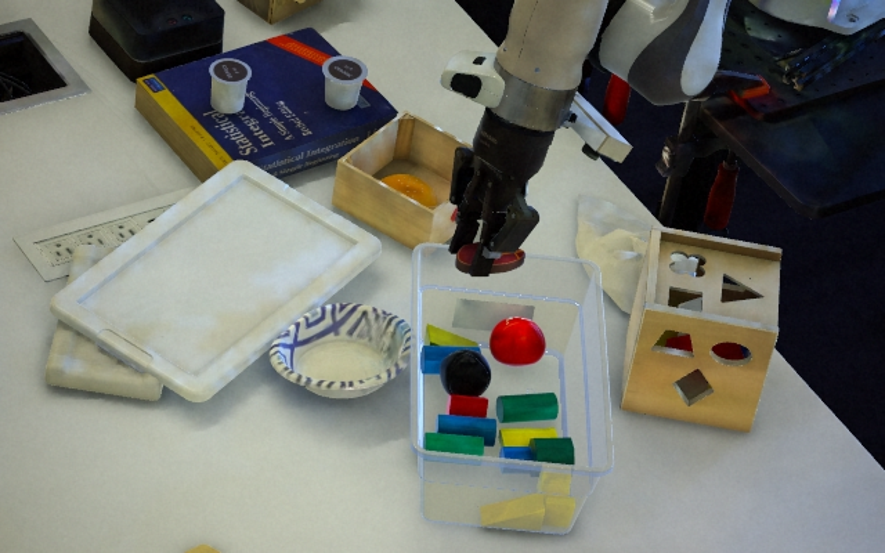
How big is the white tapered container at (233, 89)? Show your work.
Physical size ~ 6.2 cm
Edges: (230, 58), (230, 113)
Size in pixels = 113 - 58 = 55 px
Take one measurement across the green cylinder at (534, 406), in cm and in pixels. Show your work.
Physical size ~ 6.4 cm
Edges: (496, 409), (558, 405)
Size in pixels = sqrt((558 - 496)**2 + (409 - 405)**2) = 62 px
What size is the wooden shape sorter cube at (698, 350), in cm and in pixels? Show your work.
Physical size ~ 19.8 cm
Edges: (686, 421), (719, 237)
Size in pixels = sqrt((719 - 686)**2 + (421 - 237)**2) = 187 px
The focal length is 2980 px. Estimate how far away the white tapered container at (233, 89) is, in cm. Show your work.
Depth = focal length * physical size / size in pixels = 2980 * 6.2 / 55 = 335.9 cm
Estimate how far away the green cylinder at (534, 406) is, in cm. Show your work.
Depth = focal length * physical size / size in pixels = 2980 * 6.4 / 62 = 307.6 cm
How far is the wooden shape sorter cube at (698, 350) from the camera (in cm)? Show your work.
Depth = focal length * physical size / size in pixels = 2980 * 19.8 / 187 = 315.5 cm
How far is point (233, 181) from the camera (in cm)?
327.1
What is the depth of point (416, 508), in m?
2.985
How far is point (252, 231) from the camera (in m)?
3.223
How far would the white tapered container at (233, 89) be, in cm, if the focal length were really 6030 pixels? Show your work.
Depth = focal length * physical size / size in pixels = 6030 * 6.2 / 55 = 679.7 cm
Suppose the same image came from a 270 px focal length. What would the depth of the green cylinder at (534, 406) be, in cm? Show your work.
Depth = focal length * physical size / size in pixels = 270 * 6.4 / 62 = 27.9 cm
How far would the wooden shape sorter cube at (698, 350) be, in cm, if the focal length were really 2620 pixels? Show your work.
Depth = focal length * physical size / size in pixels = 2620 * 19.8 / 187 = 277.4 cm
